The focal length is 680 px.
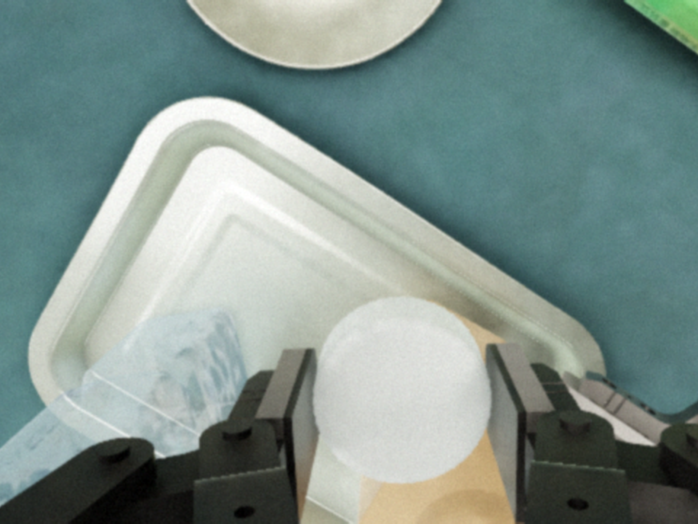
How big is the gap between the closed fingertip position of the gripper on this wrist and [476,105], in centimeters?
19.2

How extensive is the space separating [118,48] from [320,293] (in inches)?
5.68

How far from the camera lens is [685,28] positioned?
255 millimetres

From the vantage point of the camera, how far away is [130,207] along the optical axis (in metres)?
0.313

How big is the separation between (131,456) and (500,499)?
0.129m

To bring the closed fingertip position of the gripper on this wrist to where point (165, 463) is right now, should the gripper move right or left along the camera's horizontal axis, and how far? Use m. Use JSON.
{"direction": "left", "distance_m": 0.042}

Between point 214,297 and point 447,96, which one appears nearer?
point 447,96

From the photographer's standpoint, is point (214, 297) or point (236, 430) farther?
point (214, 297)

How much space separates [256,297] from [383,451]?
7.64 inches

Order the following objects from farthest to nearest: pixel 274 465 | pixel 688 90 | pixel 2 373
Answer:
1. pixel 2 373
2. pixel 688 90
3. pixel 274 465

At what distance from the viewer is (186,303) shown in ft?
1.109

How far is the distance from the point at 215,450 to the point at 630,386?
0.283 metres

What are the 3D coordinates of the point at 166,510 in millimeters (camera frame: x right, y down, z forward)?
(-28, 38, 106)

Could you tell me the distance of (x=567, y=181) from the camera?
31.4cm

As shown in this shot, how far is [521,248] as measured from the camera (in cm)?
32.3

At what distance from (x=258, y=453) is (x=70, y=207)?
261 mm

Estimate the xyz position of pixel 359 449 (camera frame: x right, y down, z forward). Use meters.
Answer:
(0.002, 0.041, 0.150)

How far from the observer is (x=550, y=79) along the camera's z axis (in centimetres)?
30.3

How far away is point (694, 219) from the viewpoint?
0.315 metres

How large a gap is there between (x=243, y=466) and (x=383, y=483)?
12.8cm

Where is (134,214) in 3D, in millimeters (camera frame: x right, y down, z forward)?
(-98, -22, 317)

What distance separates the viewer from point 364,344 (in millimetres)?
144

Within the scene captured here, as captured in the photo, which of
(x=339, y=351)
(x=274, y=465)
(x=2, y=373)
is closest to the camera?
(x=274, y=465)

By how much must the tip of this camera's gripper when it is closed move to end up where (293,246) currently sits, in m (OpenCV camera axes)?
(-0.038, -0.037, 0.176)

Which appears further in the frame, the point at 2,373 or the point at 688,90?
the point at 2,373

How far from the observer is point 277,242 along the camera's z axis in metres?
0.327

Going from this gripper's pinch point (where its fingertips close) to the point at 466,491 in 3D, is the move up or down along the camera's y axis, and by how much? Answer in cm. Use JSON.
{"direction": "down", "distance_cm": 3.9}
